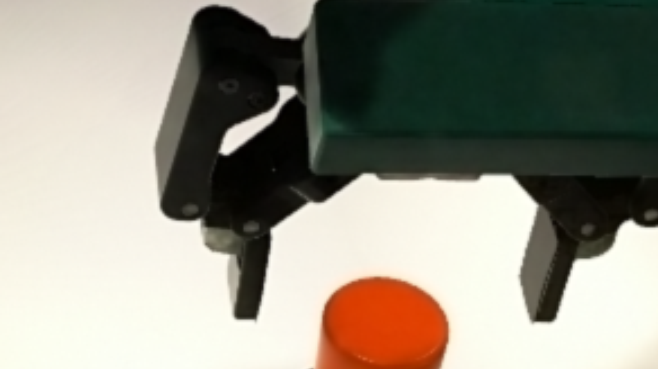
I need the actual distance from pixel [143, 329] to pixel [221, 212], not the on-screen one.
~0.318 m
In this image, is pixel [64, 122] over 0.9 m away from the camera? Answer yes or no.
Yes.
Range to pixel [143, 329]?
Somewhere near 0.985 m.
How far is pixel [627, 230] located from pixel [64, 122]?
About 0.261 m, straight-line.
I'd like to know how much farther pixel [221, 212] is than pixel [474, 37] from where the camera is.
Close to 0.130 m.
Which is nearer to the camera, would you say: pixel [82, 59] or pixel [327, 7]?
Pixel [327, 7], I think.
